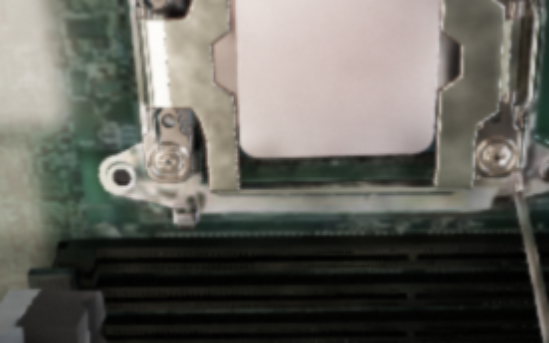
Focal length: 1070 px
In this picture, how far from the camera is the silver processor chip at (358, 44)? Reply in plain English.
About 212 mm.
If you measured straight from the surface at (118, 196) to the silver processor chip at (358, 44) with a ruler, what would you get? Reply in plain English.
Around 65 mm.
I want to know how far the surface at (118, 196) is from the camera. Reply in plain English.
It's 238 mm away.
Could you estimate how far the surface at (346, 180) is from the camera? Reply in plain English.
Somewhere near 232 mm.
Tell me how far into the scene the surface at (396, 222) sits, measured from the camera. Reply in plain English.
Estimated at 238 mm.
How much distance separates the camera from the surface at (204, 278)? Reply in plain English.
Looks like 245 mm.
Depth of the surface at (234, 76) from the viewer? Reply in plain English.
Maybe 218 mm.
